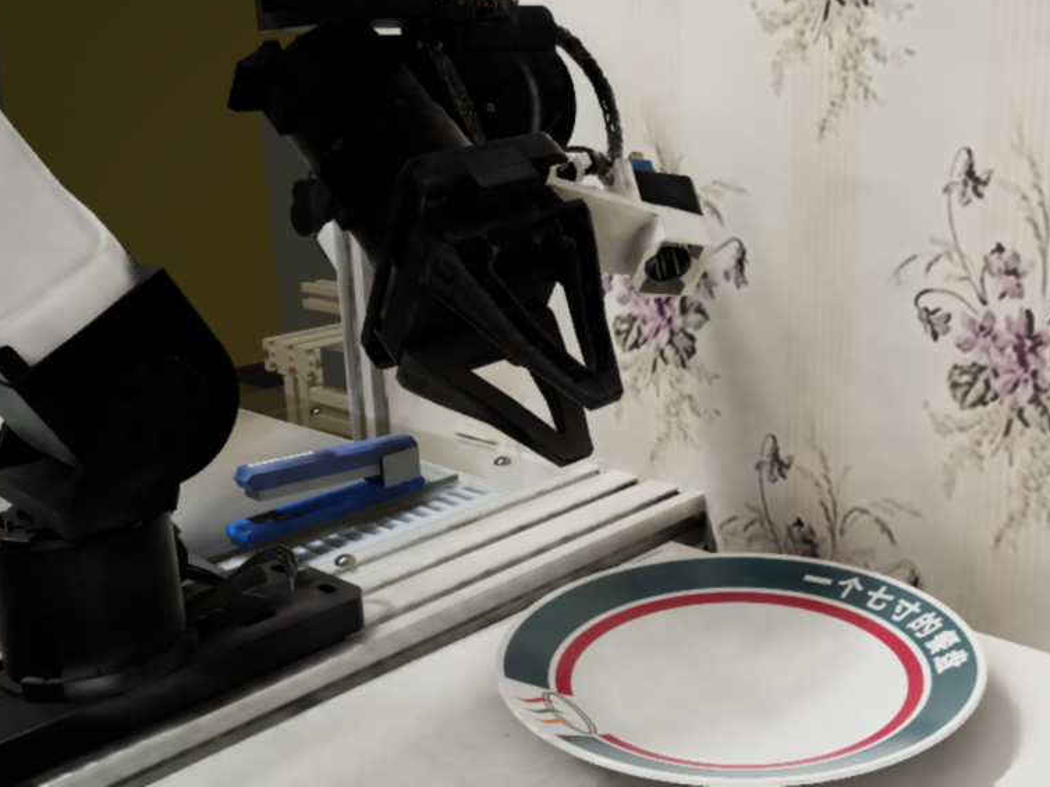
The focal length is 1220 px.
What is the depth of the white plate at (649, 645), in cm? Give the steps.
Actual span ≈ 18.0 cm
Edge pixels: (494, 669), (987, 669)
Span in pixels = 987 - 494 = 493 px
Distance from the camera = focal length * actual span / span in pixels = 1220 * 18.0 / 493 = 44.5 cm
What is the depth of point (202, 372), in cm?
44.5
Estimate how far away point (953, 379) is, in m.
0.569
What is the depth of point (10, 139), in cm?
39.9
